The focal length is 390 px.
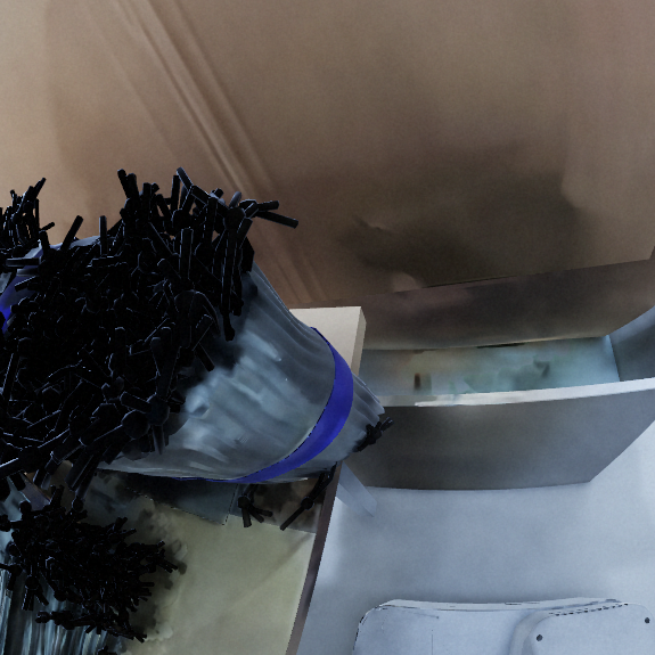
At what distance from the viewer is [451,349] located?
32.11 inches

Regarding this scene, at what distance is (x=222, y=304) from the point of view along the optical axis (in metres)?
0.14

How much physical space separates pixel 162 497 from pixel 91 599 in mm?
117

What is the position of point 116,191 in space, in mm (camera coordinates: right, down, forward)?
(-180, -115, 282)

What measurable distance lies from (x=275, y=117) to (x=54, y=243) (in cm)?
31.2

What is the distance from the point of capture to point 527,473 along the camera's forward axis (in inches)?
28.45

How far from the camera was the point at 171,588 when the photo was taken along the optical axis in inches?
9.04

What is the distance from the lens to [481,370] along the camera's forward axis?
2.494 ft

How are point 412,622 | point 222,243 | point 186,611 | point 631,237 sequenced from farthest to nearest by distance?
point 412,622 > point 631,237 > point 186,611 > point 222,243

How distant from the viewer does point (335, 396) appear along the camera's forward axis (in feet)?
0.67

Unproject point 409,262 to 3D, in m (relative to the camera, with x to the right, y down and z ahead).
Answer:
(0.069, -0.053, 0.315)

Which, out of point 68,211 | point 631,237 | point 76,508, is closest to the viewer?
point 76,508

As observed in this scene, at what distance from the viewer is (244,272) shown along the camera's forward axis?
145mm

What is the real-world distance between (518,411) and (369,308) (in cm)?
26.3

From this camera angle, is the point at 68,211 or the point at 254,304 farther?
the point at 68,211

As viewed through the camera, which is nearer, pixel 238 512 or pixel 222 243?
pixel 222 243

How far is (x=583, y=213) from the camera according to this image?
249mm

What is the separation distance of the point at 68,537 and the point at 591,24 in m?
0.44

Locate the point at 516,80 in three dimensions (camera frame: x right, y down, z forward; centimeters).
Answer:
(11.5, -13.9, 17.5)

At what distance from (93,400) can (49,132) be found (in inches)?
10.69

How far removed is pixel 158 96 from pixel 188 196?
0.450 ft

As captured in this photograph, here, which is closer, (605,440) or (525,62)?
(525,62)

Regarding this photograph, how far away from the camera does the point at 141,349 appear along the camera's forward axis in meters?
0.12
